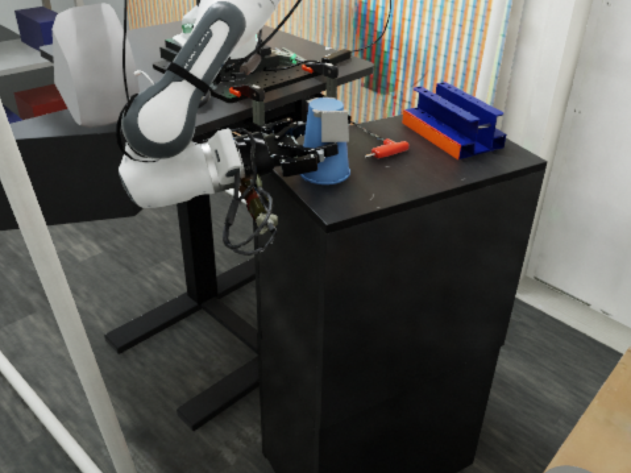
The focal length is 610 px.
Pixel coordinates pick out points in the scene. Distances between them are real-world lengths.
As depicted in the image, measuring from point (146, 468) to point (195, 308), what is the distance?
2.001 feet

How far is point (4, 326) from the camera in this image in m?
2.157

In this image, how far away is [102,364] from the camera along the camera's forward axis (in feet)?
6.614

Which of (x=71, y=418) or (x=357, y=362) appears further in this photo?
(x=71, y=418)

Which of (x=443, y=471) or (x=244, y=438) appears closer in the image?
(x=443, y=471)

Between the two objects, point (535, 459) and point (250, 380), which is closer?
point (535, 459)

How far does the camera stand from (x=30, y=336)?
211.6 cm

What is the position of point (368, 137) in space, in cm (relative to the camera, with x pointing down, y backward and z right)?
(-20.2, -123.0, 10.8)

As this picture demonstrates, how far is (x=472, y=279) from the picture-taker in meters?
1.239

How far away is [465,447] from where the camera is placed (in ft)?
5.354

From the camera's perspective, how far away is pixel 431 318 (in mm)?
1237

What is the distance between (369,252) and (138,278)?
5.012 ft

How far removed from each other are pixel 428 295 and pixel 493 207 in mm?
213

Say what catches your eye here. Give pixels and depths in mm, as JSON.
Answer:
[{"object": "blue wrench holder", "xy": [476, 129], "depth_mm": 1138}]

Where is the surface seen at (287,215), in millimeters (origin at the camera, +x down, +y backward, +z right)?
(-39, -1106, -48)

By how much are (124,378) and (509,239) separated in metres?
1.303

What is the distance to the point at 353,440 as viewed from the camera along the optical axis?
1.343m

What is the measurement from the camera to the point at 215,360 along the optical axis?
202.9 centimetres
